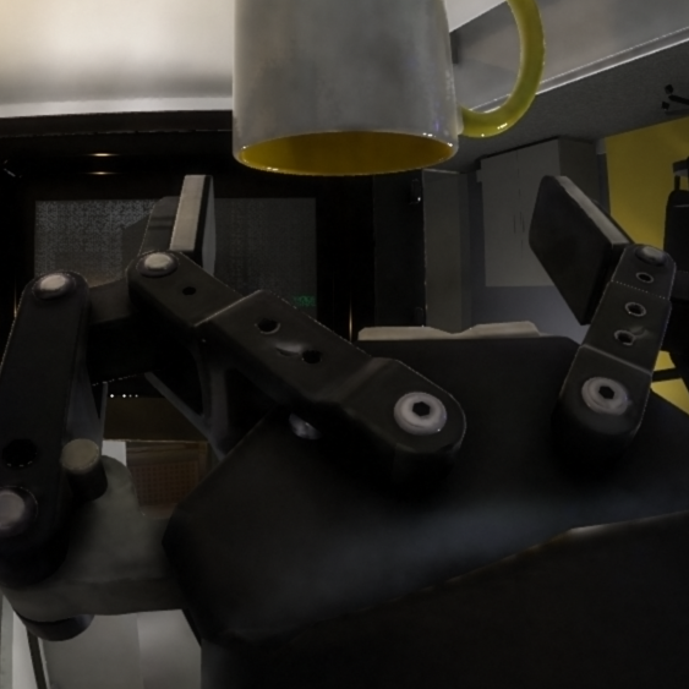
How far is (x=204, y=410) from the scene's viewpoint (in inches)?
4.13

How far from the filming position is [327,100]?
0.176 metres

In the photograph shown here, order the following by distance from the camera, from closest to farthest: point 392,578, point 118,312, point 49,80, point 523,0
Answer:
point 392,578, point 118,312, point 523,0, point 49,80

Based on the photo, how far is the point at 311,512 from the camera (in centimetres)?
7.2

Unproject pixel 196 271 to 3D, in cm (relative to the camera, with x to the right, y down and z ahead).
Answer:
(-2.6, -1.3, 10.5)

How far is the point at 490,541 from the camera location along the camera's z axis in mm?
70

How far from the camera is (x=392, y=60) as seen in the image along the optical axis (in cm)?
17.7

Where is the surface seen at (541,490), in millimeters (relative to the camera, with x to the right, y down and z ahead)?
(25, 19, 76)

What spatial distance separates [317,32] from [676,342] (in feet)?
0.444

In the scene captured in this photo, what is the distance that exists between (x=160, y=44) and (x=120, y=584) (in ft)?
1.092

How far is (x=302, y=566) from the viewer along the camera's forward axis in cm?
6.6

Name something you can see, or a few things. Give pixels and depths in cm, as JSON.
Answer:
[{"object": "white cup", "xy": [381, 70], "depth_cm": 17.6}]

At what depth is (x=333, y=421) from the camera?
76 mm

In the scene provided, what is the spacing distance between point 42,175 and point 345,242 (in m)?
0.233

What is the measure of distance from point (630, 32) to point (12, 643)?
1.027m

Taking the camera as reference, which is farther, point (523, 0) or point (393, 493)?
point (523, 0)

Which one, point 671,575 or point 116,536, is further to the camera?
point 116,536

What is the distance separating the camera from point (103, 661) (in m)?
1.655
